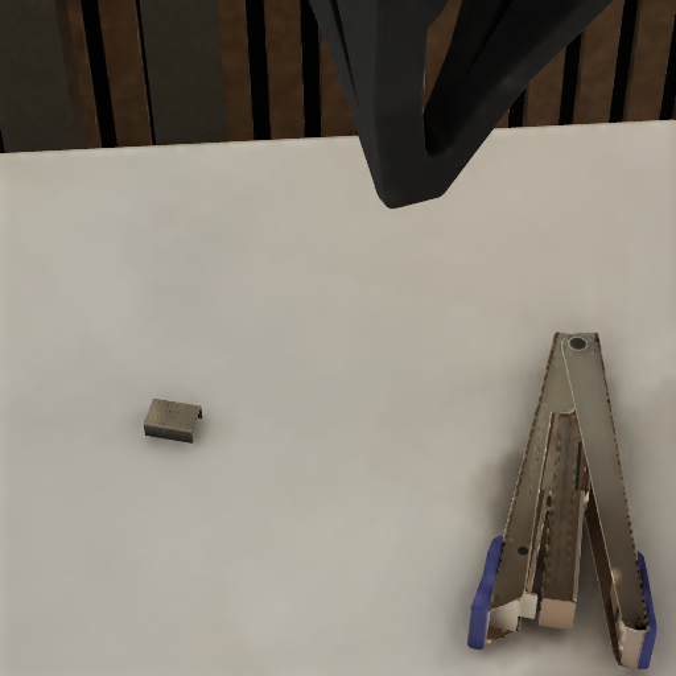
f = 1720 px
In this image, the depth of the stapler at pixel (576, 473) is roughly 16 inches.
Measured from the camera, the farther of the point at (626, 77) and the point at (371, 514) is the point at (626, 77).
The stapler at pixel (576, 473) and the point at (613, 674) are 2 inches apart.
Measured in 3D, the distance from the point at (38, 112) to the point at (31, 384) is 25 inches.
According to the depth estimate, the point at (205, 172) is 20 inches from the camera.
